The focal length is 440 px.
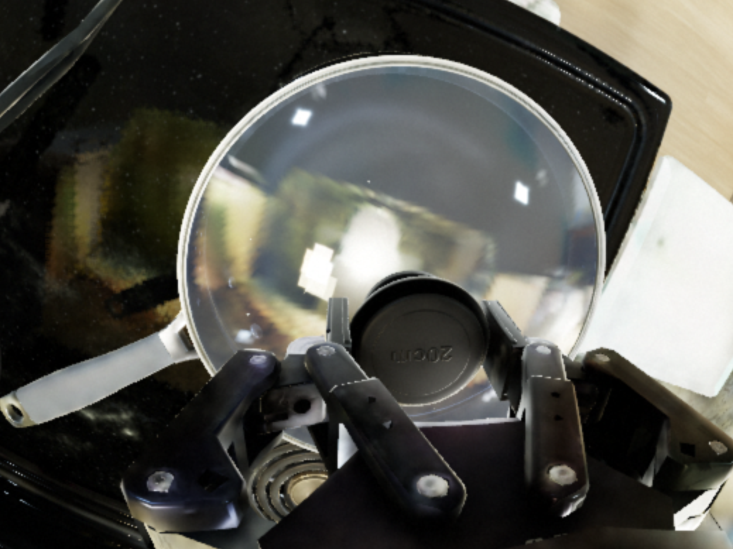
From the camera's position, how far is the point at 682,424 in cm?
8.7

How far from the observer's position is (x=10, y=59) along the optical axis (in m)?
0.225

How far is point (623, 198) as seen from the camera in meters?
0.283

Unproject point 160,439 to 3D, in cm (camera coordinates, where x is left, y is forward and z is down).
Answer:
(4.2, 8.0, 3.4)

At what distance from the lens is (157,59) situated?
240 millimetres

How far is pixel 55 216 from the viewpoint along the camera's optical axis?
0.888 ft

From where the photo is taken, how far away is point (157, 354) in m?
0.234

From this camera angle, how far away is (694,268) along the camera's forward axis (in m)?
0.365

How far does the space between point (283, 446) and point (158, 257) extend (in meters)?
0.177

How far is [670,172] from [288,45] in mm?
338

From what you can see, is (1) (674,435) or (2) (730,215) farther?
(2) (730,215)

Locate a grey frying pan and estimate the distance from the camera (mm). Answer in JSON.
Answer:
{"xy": [127, 366], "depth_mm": 229}

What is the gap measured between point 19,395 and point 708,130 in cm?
179.0

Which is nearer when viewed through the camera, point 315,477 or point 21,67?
point 21,67

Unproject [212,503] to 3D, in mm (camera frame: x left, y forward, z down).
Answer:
(26, 67, 40)

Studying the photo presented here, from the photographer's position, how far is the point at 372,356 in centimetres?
14.7

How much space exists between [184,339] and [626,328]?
1.273 ft

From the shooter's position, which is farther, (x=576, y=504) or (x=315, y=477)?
(x=315, y=477)
